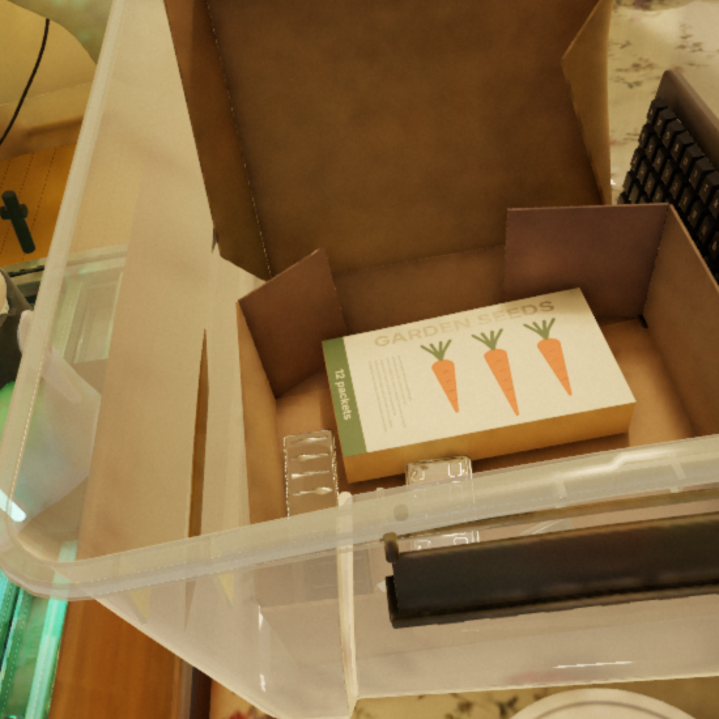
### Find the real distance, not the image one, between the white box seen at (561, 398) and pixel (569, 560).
31.8 cm

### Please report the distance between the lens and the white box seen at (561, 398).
53.6 cm

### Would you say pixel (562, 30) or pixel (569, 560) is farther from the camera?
pixel (562, 30)

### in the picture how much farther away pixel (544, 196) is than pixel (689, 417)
11.3 cm

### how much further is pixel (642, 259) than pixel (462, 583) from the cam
35.4 cm

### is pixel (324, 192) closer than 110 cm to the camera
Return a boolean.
true

